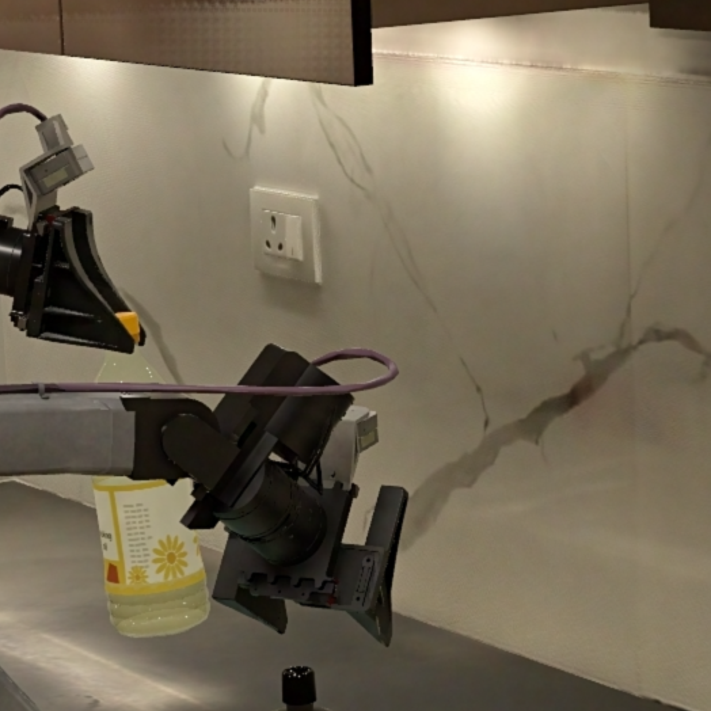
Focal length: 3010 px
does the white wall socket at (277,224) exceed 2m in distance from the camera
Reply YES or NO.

YES.

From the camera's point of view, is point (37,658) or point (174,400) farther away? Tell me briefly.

Point (37,658).

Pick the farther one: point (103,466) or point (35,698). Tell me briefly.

Point (35,698), I'd say.

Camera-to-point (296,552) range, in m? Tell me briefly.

2.18m.

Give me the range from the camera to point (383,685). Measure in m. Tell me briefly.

Estimated at 2.76m.

